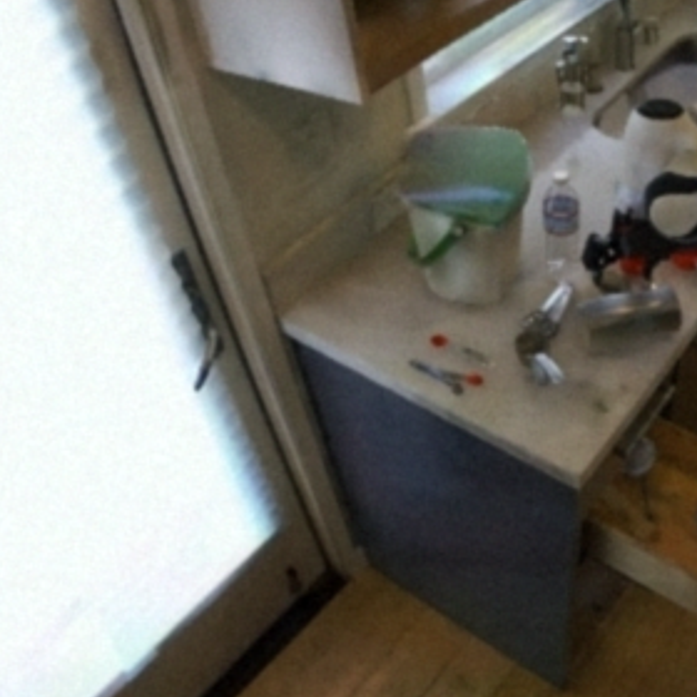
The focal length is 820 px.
distance to point (411,685) minus distance to the bin at pixel (464,192) (metres) = 0.6
the bin at pixel (464,192) distance from the kitchen cabinet drawers at pixel (665,571) (metres) = 0.7
point (466,429) depth (from camera) (metres) = 1.3
measured distance point (491,424) to point (670,583) (metres) = 0.4
